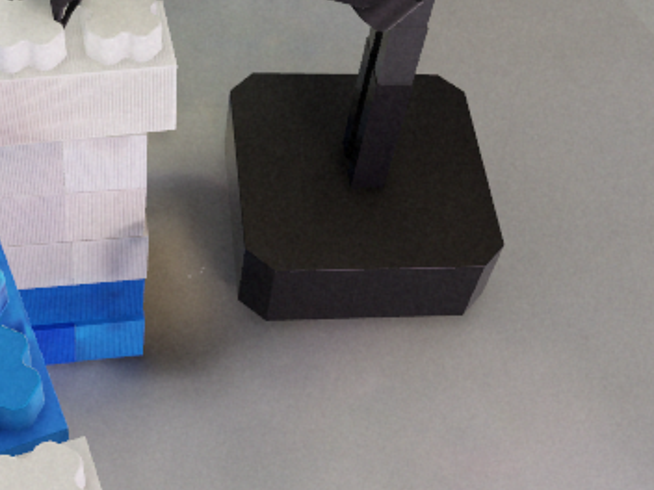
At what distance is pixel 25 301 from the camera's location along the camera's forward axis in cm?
233.4

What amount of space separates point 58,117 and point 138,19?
0.207m

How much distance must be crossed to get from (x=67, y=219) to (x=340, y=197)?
0.725 m

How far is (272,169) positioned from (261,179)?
4.0 centimetres

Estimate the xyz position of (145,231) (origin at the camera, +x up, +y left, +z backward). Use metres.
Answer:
(0.028, 0.360, -2.231)

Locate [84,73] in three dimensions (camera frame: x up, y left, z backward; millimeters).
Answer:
(263, 371, -1714)

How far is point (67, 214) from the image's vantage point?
212.1cm

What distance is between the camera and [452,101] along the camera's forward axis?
2.864m

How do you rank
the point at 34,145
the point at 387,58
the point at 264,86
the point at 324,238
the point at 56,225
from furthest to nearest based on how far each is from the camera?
the point at 264,86
the point at 324,238
the point at 387,58
the point at 56,225
the point at 34,145

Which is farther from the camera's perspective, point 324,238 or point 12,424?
point 324,238

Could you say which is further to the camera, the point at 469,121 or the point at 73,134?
the point at 469,121

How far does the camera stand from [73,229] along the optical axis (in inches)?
85.10

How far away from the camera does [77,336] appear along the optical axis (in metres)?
2.462

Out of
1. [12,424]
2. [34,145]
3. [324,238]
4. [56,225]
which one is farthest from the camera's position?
[324,238]

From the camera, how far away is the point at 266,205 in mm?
2585

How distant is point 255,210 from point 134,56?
2.862 feet

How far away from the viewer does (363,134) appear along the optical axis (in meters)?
2.503

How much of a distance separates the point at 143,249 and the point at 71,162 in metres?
0.312

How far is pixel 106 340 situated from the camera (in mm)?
2499

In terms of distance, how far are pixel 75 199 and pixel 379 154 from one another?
76.4cm

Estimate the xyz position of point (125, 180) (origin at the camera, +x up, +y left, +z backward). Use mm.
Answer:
(119, 373, -2075)

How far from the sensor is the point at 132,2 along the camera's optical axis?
174.3 centimetres

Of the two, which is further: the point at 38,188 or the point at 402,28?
the point at 402,28
